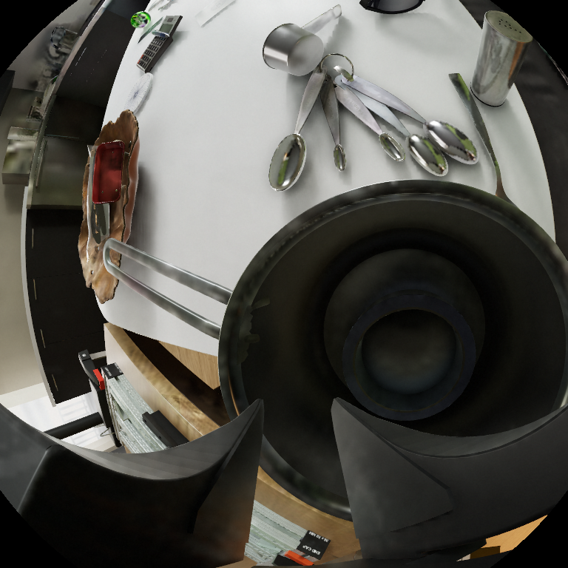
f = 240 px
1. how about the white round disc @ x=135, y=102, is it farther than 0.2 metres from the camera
yes
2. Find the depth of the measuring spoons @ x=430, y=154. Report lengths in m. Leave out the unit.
0.131
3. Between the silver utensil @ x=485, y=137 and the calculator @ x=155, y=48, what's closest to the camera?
silver utensil
